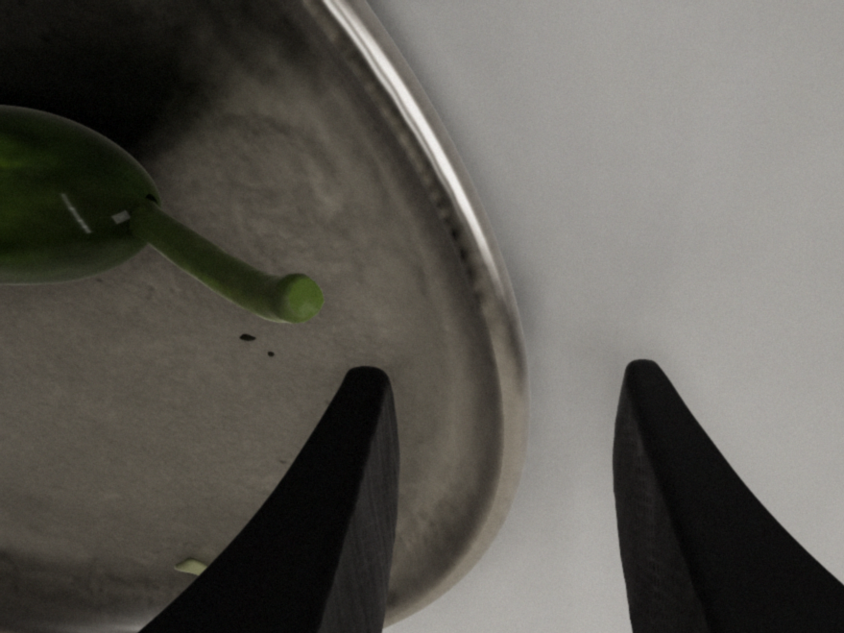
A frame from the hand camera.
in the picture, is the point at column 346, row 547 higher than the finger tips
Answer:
No
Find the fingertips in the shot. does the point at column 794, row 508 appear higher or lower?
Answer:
Lower
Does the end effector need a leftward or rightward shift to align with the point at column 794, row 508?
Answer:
Right
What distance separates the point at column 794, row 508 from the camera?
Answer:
6.9in
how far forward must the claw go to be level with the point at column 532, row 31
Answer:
0.5in
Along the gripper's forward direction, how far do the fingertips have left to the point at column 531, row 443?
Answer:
0.9in
